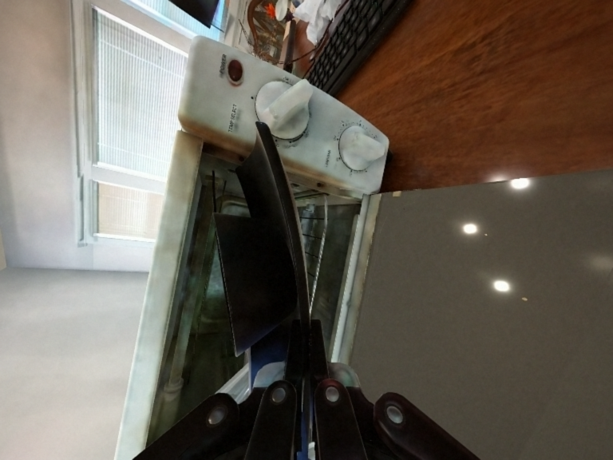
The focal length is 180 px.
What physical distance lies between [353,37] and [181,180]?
36.2 centimetres

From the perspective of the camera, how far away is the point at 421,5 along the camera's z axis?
21.1 cm

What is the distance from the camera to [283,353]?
110 millimetres

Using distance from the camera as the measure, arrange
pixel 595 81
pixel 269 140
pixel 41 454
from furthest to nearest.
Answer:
1. pixel 41 454
2. pixel 595 81
3. pixel 269 140

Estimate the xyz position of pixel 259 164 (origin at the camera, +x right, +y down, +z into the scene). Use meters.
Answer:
(-0.031, -0.043, 0.121)

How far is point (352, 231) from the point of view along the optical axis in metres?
0.199

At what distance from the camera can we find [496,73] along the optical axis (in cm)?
14.1

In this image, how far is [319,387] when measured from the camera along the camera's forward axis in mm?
63

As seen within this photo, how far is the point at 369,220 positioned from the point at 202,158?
164 mm

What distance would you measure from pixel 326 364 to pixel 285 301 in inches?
1.50

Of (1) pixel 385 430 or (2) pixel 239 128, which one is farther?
(2) pixel 239 128

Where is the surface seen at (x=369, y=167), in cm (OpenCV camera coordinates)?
(6.3, -6.3, 18.3)

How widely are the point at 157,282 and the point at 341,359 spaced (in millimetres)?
184

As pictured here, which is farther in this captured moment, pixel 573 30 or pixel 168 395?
pixel 168 395

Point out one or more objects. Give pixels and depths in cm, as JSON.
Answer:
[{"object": "black pan", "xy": [259, 294], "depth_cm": 9.3}, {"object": "oven rack", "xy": [326, 208], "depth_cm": 18.3}, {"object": "artificial flowers", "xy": [279, 6], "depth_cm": 65.9}]

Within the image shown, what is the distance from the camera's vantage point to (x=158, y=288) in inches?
4.67

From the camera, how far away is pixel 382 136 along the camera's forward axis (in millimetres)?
187

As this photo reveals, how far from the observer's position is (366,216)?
194 millimetres
